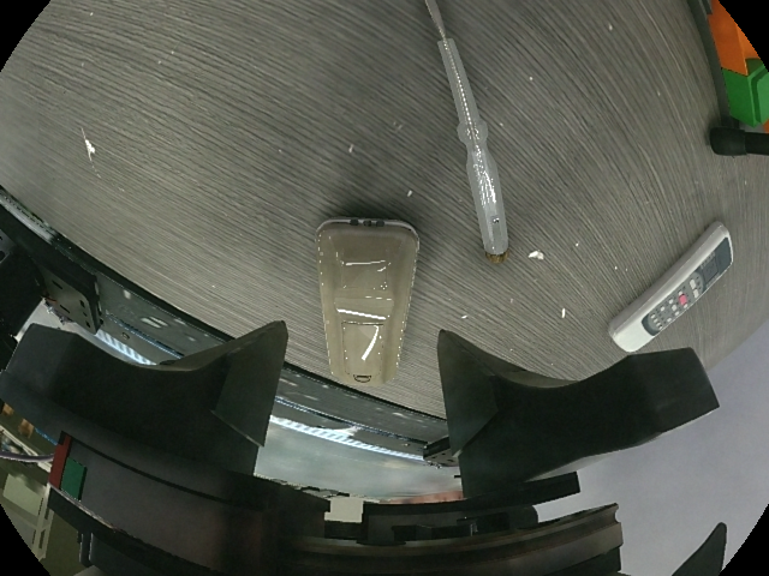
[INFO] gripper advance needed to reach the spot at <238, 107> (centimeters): 5.0
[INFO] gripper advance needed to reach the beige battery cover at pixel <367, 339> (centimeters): 1.4
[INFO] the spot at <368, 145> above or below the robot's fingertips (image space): above
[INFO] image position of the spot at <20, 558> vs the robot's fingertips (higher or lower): lower
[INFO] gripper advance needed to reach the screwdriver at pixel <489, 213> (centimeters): 3.1
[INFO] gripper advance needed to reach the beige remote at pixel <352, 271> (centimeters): 2.0
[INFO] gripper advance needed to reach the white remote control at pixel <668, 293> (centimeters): 2.0
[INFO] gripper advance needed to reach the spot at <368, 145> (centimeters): 4.7
